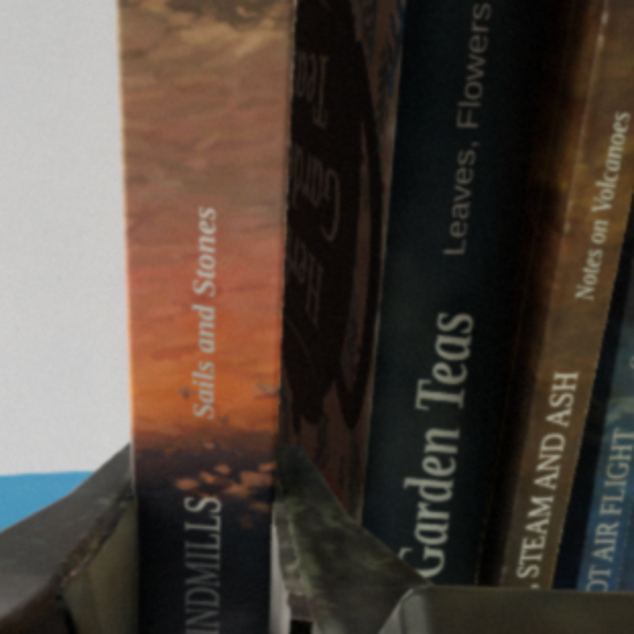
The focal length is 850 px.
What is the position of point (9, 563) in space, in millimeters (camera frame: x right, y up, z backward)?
(-31, -24, -83)

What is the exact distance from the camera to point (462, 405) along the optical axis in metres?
0.14

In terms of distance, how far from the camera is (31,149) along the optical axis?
0.51 meters

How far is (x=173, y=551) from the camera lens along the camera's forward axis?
0.12 m

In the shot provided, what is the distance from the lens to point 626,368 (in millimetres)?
157

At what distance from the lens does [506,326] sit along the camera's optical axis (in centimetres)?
14.2

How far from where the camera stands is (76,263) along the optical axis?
55.1 centimetres

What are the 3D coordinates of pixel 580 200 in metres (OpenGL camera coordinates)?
(0.037, 0.017, -0.122)

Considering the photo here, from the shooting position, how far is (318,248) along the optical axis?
0.600ft

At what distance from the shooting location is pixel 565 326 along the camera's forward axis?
0.428ft

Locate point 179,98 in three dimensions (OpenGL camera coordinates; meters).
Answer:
(-0.016, 0.024, -0.093)

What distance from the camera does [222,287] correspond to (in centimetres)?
10.2

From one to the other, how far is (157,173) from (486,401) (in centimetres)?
7.5
